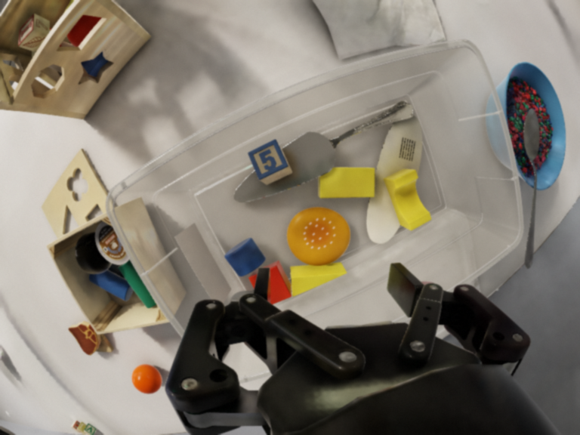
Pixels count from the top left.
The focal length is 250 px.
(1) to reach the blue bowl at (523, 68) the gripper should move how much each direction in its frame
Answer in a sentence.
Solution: Go 290 millimeters right, 229 millimeters up and 61 millimeters forward.
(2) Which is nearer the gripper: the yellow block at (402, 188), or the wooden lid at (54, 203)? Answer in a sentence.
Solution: It's the yellow block that's closer.
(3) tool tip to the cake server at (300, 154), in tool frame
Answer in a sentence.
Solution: You'd move 13 millimeters left, 82 millimeters up and 102 millimeters forward.
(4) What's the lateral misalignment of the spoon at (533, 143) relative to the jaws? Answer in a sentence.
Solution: It comes to 309 millimeters right.
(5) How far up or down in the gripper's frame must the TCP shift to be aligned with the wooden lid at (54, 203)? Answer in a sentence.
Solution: The up/down offset of the wooden lid at (54, 203) from the tool axis, in the gripper's frame, is 39 millimeters up.
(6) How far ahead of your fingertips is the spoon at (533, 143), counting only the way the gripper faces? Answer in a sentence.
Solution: That'd be 67 millimeters.
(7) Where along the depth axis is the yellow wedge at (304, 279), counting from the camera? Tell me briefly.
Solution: Roughly 260 millimeters from the viewpoint.
